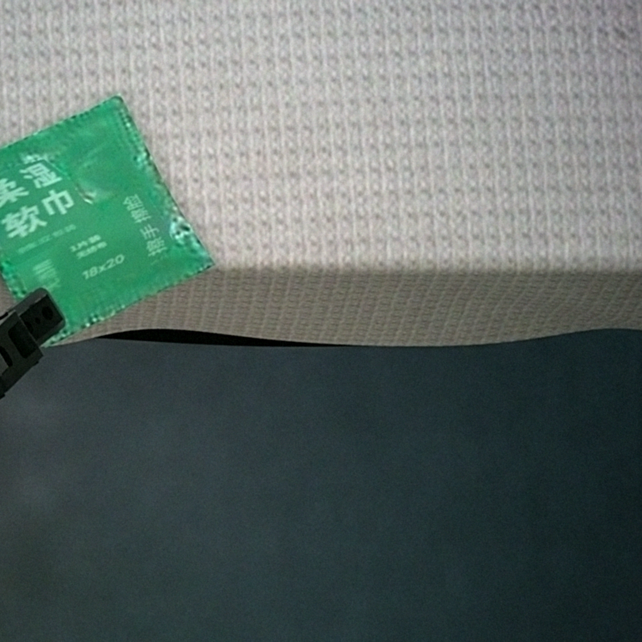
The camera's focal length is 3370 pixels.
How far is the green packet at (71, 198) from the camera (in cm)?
165.1
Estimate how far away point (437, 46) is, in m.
1.66
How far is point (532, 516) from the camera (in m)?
2.36
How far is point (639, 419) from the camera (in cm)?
237.8
